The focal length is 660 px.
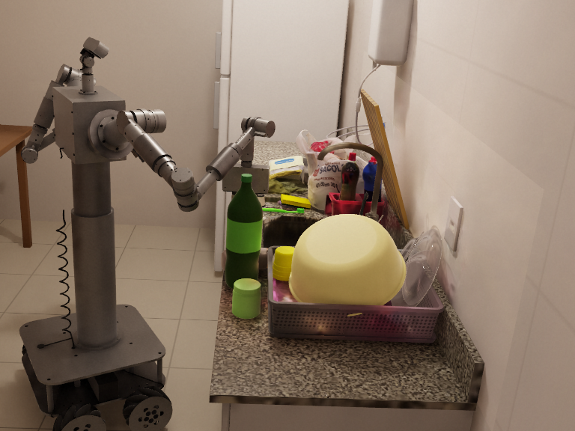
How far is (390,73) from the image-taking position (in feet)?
8.202

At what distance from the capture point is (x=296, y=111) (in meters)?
3.618

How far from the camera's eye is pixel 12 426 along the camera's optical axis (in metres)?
2.601

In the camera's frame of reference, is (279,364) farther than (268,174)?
No

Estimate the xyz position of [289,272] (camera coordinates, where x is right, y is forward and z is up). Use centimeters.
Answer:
(0.5, 180.4, -15.6)

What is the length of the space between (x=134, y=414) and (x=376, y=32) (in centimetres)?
165.3

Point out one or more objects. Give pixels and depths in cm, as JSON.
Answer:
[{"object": "yellow sponge", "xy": [299, 202], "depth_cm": 251.0}, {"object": "green bottle", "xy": [245, 251], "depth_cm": 180.2}, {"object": "steel tap", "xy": [379, 165], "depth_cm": 214.8}, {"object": "grey dish rack", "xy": [278, 313], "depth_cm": 161.2}, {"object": "dark detergent bottle", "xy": [347, 182], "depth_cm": 236.2}, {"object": "pale yellow basin", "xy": [320, 267], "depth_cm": 161.5}]

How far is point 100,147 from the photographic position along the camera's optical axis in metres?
2.179

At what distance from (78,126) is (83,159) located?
119mm

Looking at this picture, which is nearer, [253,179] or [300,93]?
[253,179]

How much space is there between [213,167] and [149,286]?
2025mm

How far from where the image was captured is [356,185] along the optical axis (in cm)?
237.8

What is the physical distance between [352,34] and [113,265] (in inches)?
71.30

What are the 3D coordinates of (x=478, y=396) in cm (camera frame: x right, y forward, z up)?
(41.1, 142.8, -39.0)

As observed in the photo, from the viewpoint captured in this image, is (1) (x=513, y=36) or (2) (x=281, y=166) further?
(2) (x=281, y=166)

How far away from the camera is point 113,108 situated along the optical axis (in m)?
2.271

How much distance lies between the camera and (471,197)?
1.534 metres

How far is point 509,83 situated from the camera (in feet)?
4.393
